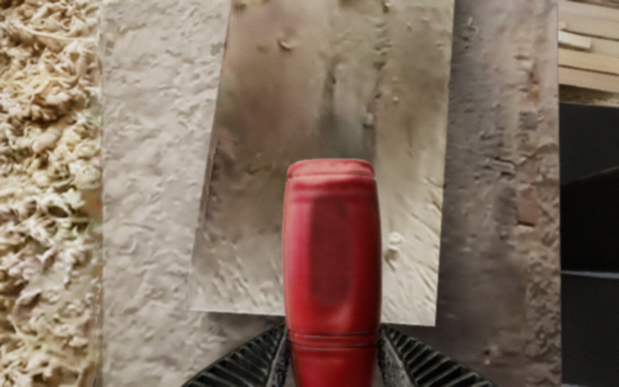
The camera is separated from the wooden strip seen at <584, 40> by 96.3 cm.
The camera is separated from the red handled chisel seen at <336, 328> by 13.5 cm.
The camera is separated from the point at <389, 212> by 19.7 cm.
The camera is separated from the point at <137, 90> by 24.3 cm.
